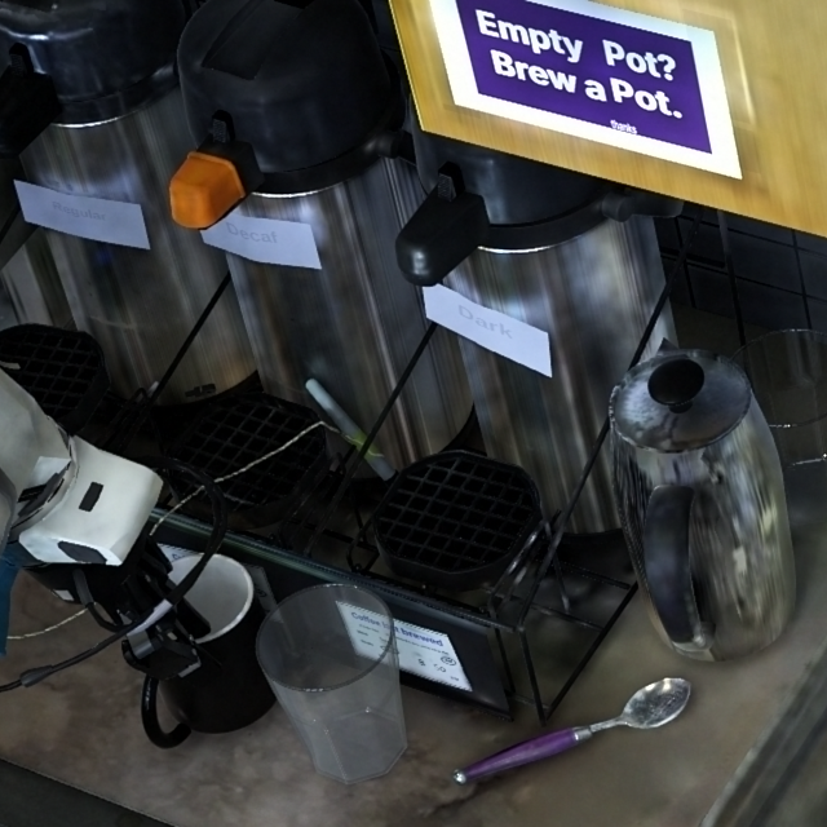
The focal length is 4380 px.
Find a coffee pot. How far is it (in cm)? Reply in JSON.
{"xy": [668, 433], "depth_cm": 283.5}
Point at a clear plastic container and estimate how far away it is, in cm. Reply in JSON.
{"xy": [343, 637], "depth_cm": 294.5}
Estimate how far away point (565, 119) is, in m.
2.61
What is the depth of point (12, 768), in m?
3.01
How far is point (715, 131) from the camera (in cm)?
254.8
